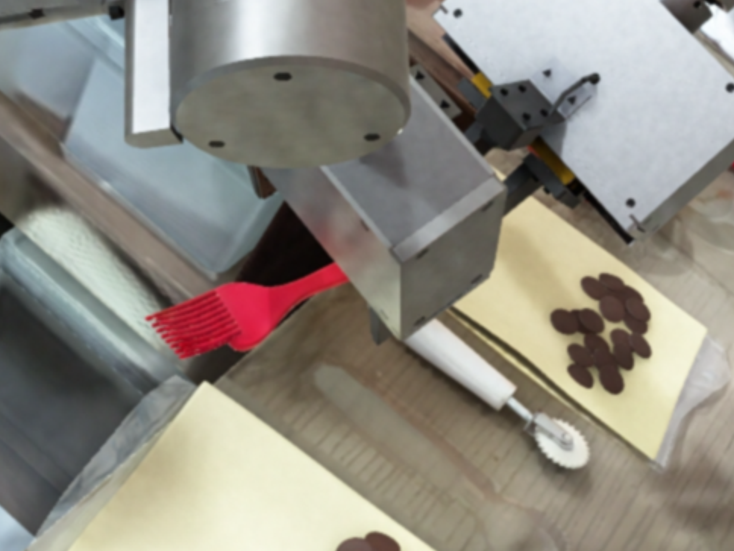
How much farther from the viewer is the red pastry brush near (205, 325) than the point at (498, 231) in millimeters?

approx. 130mm

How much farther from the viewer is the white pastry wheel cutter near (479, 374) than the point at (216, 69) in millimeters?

approx. 624mm

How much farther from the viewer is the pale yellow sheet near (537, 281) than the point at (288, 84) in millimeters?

approx. 740mm

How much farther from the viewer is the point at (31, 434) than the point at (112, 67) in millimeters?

approx. 311mm

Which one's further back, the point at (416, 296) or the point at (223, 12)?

the point at (416, 296)

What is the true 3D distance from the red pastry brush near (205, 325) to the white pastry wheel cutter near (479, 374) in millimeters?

approx. 336mm

